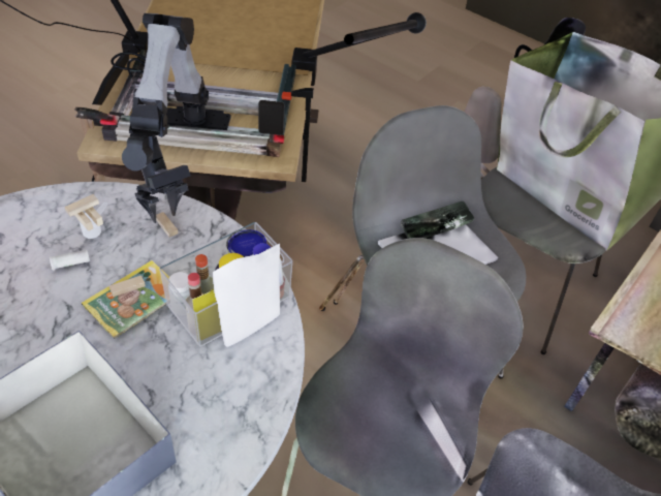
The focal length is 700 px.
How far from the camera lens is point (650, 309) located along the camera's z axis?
2085mm

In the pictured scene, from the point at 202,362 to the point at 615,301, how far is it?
1.26 meters

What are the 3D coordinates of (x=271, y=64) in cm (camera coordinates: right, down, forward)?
(-19.6, -60.6, 232.9)

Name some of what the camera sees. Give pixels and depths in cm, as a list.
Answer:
- tote bag (584, 172): 214.1 cm
- chair (505, 200): 233.6 cm

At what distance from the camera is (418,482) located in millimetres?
1658

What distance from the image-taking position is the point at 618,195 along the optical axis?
2.08 metres

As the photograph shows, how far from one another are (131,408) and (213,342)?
235 millimetres

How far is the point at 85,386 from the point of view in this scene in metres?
1.45

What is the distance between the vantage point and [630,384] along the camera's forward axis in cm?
235.1

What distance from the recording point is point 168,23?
1.62 m

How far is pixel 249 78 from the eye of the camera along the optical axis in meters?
2.27

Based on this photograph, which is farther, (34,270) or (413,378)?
(413,378)

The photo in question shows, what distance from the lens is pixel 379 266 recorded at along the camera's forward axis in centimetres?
178.6

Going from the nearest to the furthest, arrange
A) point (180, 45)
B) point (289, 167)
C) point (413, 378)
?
point (180, 45) → point (413, 378) → point (289, 167)

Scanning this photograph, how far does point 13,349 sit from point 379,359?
905 millimetres

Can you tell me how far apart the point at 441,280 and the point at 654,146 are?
0.77m

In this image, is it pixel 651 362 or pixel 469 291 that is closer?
pixel 469 291

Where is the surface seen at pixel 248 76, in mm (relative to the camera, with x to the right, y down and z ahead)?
(-265, -552, 2277)
